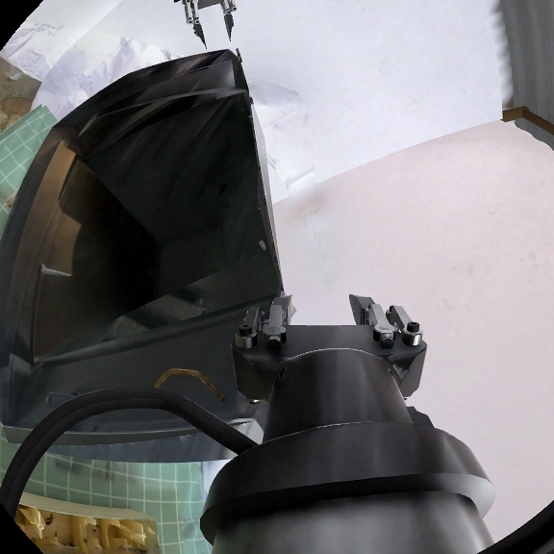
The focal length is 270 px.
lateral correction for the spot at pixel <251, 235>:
left
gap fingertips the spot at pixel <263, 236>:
307 millimetres
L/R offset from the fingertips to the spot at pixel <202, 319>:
134 millimetres to the left
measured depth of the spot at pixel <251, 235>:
563 millimetres
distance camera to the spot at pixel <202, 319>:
285 millimetres
